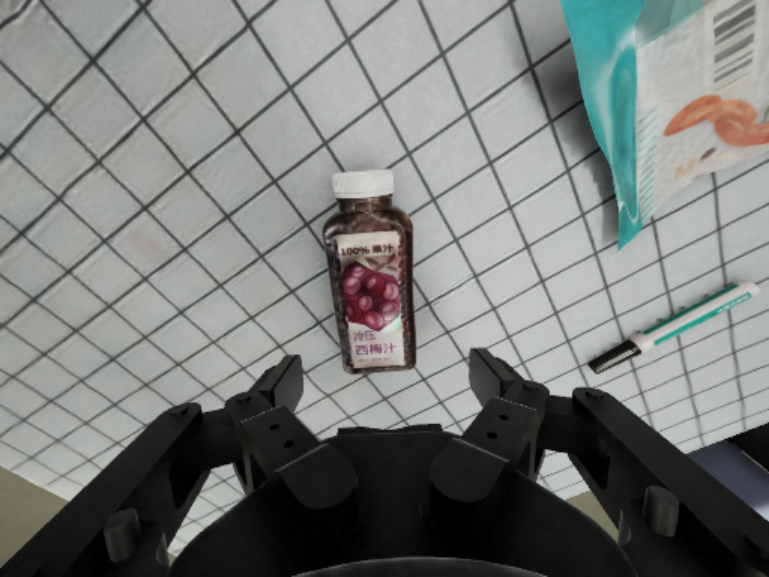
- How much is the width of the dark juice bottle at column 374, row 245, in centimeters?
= 6.1
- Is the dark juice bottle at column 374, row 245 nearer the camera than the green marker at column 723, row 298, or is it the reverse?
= dark juice bottle
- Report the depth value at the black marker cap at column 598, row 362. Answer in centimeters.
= 28.3
